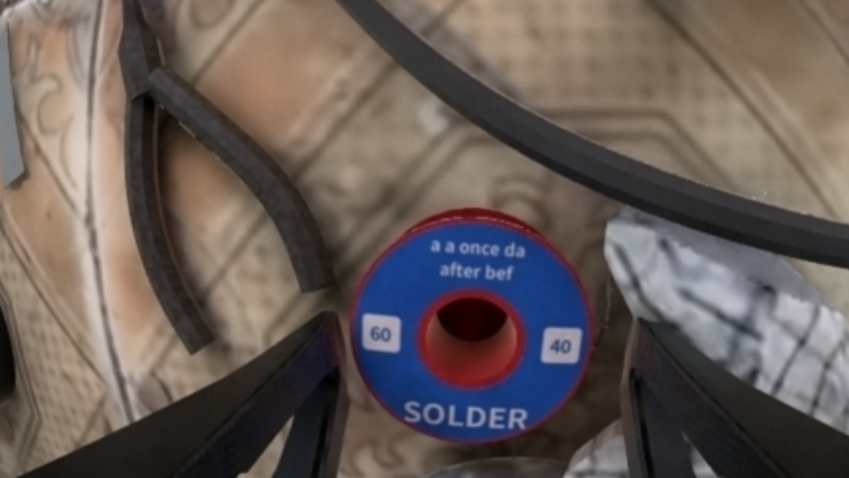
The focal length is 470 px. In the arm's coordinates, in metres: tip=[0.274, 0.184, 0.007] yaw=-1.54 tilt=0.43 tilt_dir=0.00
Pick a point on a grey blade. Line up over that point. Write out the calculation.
Grey blade: pixel (0, 66)
Going straight down, the gripper lands at: (481, 312)
Gap right in the picture ≈ -0.194 m
Gap up in the picture ≈ 0.080 m
Picture right, in the arm's axes = (cos(yaw), sin(yaw)) = (cos(-1.54), sin(-1.54)) = (0.031, -1.000)
Picture up, in the arm's axes = (-sin(yaw), cos(yaw)) = (1.000, 0.031)
Move = gap right × picture right + gap up × picture up = -0.194 × (0.031, -1.000) + 0.080 × (1.000, 0.031) = (0.074, 0.196) m
New position = tip + move = (0.274, 0.184) + (0.074, 0.196) = (0.348, 0.380) m
Distance to move = √(0.074² + 0.196²) = 0.210 m
Lined up before moving (within 0.02 m)? 0.210 ≥ 0.02, so no
